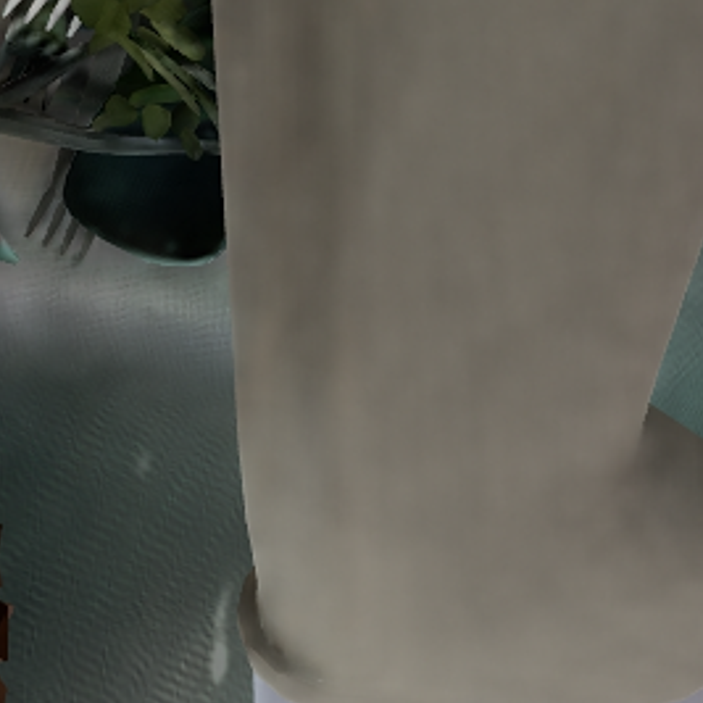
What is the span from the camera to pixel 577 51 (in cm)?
8.0

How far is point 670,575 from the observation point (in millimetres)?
116

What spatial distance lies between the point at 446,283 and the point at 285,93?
13 millimetres

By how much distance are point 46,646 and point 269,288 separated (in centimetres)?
45.5

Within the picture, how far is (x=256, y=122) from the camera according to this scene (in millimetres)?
87

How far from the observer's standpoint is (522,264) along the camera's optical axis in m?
0.090

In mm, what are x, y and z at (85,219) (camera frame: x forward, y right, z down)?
(568, -78, -39)

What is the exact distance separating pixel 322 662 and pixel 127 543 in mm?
454

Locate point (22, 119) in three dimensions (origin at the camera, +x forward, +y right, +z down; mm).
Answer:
(524, -90, -63)

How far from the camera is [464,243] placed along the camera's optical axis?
8.9 centimetres

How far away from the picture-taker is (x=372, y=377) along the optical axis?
3.81 inches

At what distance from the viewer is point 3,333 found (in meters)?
0.588

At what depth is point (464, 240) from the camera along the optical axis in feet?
0.290

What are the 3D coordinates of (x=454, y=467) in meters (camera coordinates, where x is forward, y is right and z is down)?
(0.103, 0.005, 0.006)

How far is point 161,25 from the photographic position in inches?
20.61
